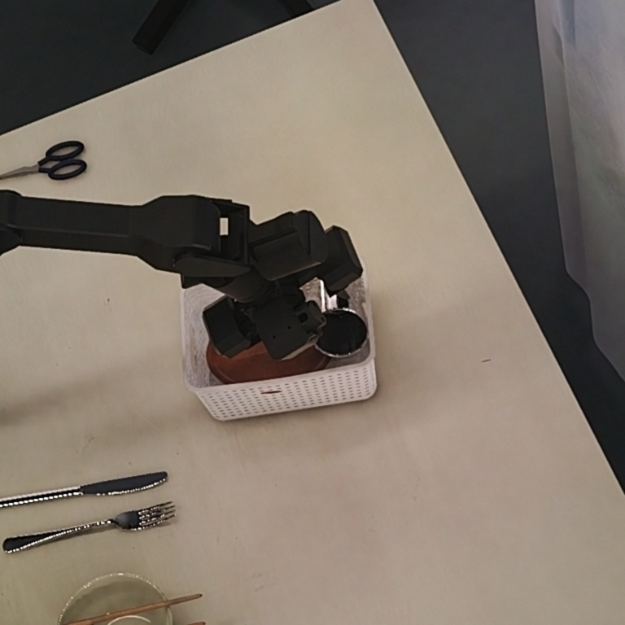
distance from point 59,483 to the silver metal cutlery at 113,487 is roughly 7 centimetres
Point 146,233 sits 179 centimetres from the camera.
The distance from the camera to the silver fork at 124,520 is 204 centimetres.
